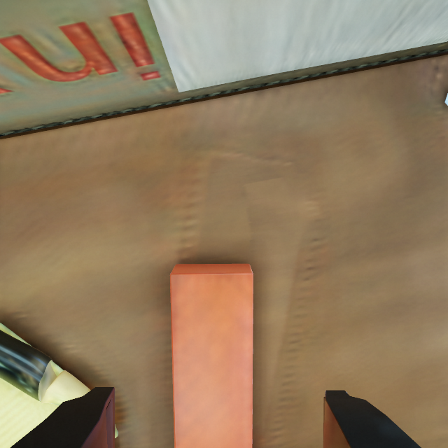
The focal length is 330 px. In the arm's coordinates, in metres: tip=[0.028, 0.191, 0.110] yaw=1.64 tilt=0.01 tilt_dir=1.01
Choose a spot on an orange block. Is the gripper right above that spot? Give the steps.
Orange block: pixel (218, 381)
Where the gripper would land: (218, 369)
Gap right in the picture ≈ 0.000 m
Gap up in the picture ≈ -0.005 m
Picture right, in the arm's axes = (cos(yaw), sin(yaw)) = (cos(1.64), sin(1.64)) = (-0.069, 0.998)
Picture up, in the arm's axes = (-sin(yaw), cos(yaw)) = (-0.998, -0.069)
Move = gap right × picture right + gap up × picture up = 0.000 × (-0.069, 0.998) + (-0.005) × (-0.998, -0.069) = (0.005, 0.000) m
Goal = tip + move = (0.028, 0.191) + (0.005, 0.000) = (0.033, 0.191) m
Distance to move = √(0.005² + 0.000²) = 0.005 m
Lined up (within 0.02 m)? 0.005 < 0.02, so yes
